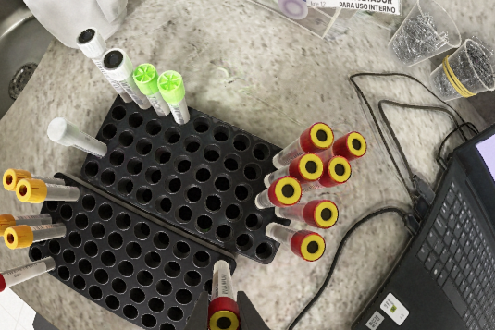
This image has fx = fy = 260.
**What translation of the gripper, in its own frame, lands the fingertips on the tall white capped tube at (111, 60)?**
left by 6.2 cm / up by 11.5 cm / forward by 5.8 cm

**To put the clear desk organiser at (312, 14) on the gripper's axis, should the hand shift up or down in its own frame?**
up

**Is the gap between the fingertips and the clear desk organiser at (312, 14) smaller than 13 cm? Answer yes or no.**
no

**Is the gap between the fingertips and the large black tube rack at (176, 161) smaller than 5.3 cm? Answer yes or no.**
no

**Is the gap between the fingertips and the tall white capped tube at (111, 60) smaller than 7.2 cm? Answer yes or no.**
no

